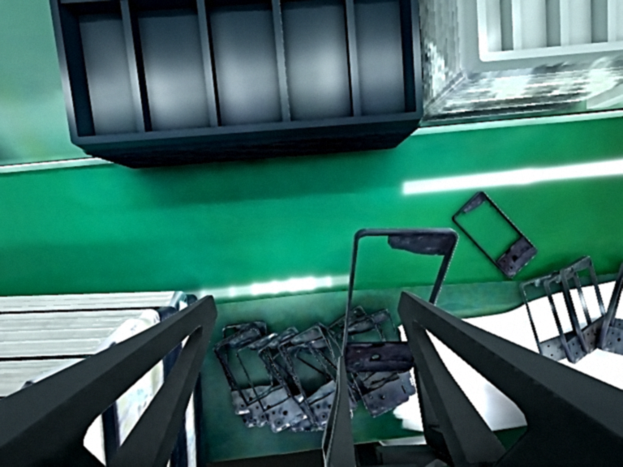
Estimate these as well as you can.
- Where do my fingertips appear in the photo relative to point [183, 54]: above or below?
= below
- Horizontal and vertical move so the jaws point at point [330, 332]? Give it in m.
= right: 0.044, then down: 0.254
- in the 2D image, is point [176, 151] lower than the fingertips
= no
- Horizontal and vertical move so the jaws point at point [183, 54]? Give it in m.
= left: 0.170, then up: 0.189
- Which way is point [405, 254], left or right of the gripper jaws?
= right
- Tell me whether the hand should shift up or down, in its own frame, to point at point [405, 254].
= down
